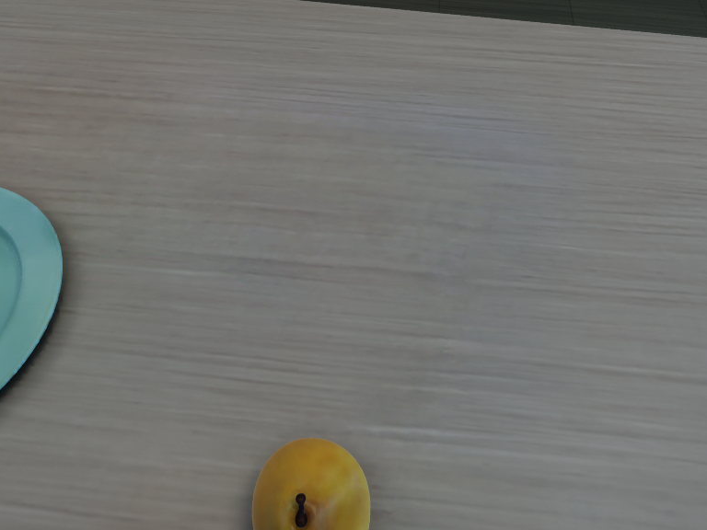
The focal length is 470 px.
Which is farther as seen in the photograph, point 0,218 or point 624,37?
point 624,37

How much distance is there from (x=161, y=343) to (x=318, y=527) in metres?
0.194

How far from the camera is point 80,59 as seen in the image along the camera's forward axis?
1.738ft

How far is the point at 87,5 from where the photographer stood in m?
0.587

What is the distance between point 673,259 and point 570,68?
25.7 centimetres

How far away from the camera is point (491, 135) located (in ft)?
1.584

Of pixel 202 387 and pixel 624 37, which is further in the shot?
pixel 624 37

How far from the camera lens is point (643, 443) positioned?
0.328 metres

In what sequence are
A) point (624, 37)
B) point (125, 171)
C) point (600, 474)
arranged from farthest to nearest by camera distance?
point (624, 37), point (125, 171), point (600, 474)

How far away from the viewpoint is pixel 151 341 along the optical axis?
0.353 meters

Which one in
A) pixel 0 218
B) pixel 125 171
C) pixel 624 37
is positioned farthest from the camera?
pixel 624 37

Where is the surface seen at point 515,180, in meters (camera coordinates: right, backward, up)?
(0.153, -0.451, 0.080)

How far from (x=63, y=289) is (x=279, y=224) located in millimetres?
183

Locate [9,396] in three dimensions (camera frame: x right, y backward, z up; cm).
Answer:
(-24.5, -32.7, -9.3)

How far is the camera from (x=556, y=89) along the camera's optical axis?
52.4cm

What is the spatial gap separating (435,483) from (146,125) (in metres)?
0.424

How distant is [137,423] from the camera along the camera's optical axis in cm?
32.1

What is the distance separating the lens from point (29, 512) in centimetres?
29.0

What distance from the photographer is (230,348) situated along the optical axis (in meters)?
0.353

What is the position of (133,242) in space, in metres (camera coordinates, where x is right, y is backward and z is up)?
(-0.190, -0.400, 0.019)

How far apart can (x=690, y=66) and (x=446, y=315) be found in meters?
0.446

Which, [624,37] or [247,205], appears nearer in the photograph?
[247,205]

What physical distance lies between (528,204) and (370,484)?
279 millimetres
